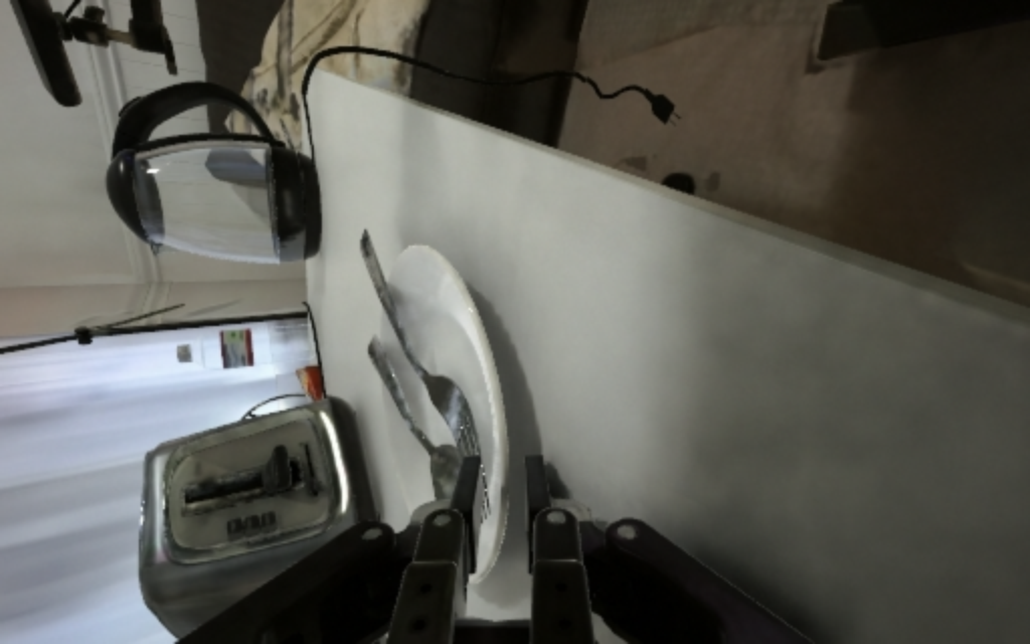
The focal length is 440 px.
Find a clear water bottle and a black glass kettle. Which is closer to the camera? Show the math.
Clear water bottle: pixel (268, 343), depth ≈ 72.1 cm
Black glass kettle: pixel (161, 182), depth ≈ 49.9 cm
Depths: 49.9 < 72.1
Answer: black glass kettle
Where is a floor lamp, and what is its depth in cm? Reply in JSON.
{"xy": [79, 333], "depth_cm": 107.3}
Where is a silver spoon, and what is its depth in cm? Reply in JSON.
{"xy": [439, 465], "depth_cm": 24.2}
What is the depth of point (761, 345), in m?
0.093
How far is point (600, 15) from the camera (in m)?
1.135
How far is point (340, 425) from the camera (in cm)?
45.1
